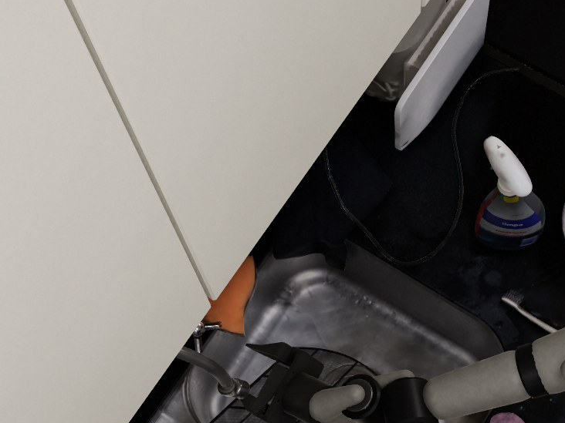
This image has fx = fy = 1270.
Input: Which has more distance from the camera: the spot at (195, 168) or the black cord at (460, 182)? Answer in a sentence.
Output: Out of the black cord at (460, 182) and the spot at (195, 168), the one further from the camera is the black cord at (460, 182).
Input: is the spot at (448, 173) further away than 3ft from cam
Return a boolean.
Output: true
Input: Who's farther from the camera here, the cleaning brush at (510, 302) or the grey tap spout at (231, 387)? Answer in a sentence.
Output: In terms of distance to the camera, between the cleaning brush at (510, 302) and the grey tap spout at (231, 387) the larger belongs to the cleaning brush.
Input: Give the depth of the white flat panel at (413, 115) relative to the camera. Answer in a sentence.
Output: The distance between the lens and the white flat panel at (413, 115) is 5.9ft.
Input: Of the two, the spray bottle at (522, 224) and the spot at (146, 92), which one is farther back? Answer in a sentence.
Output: In terms of distance to the camera, between the spray bottle at (522, 224) and the spot at (146, 92) the larger belongs to the spray bottle at (522, 224).
